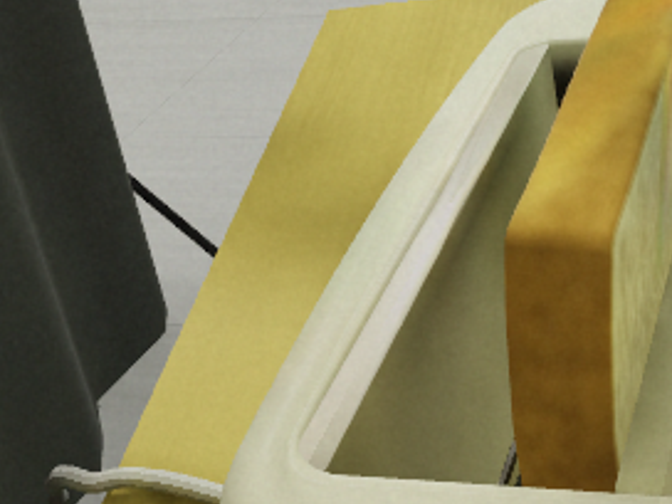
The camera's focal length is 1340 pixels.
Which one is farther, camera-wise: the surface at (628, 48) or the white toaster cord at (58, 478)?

white toaster cord at (58, 478)

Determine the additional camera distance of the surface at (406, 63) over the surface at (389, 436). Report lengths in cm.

53.4

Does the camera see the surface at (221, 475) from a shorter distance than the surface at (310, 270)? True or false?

True

